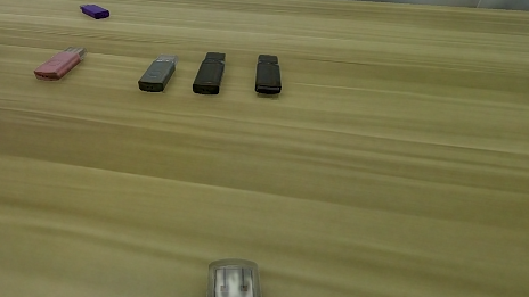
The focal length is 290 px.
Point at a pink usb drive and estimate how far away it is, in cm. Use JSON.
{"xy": [46, 72], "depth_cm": 21.6}
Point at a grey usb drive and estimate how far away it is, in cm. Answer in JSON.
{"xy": [154, 80], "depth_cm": 20.7}
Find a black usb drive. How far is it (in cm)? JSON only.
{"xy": [205, 73], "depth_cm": 21.8}
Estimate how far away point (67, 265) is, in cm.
10.9
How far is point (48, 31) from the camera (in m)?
0.31
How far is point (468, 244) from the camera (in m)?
0.12
